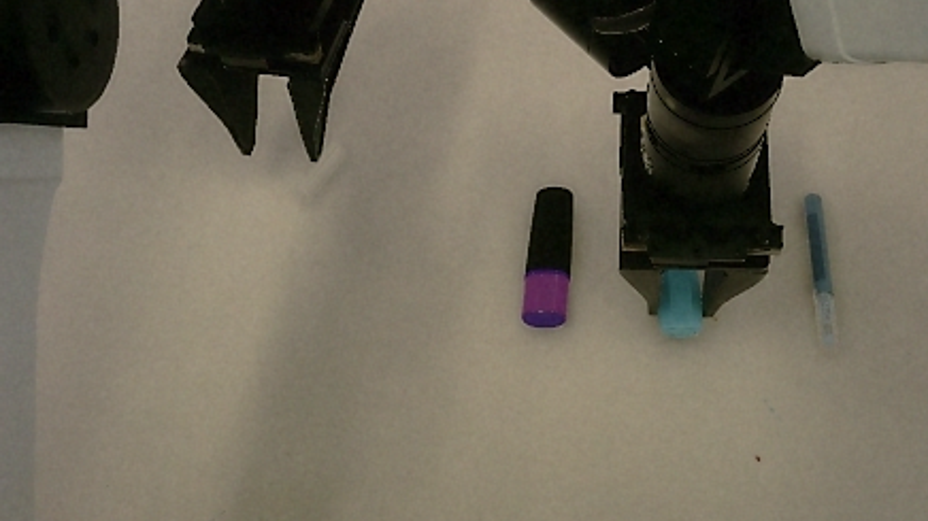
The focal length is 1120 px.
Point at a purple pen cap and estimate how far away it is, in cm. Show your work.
Pixel: (537, 307)
Opposite edges: (543, 326), (548, 272)
Size in the image = sqrt((548 - 543)^2 + (326 - 272)^2) = 54 px
Physical size: about 3.3 cm
Distance = focal length * physical size / size in the image = 1120 * 3.3 / 54 = 68.4 cm
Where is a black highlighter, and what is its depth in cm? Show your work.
Pixel: (543, 241)
Opposite edges: (530, 233), (572, 238)
Size in the image = sqrt((572 - 530)^2 + (238 - 233)^2) = 42 px
Physical size: about 2.6 cm
Distance = focal length * physical size / size in the image = 1120 * 2.6 / 42 = 69.3 cm
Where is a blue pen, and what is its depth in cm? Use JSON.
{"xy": [816, 211], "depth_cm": 69.5}
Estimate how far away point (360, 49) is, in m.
0.849
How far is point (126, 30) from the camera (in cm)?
87.8
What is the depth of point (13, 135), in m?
0.340
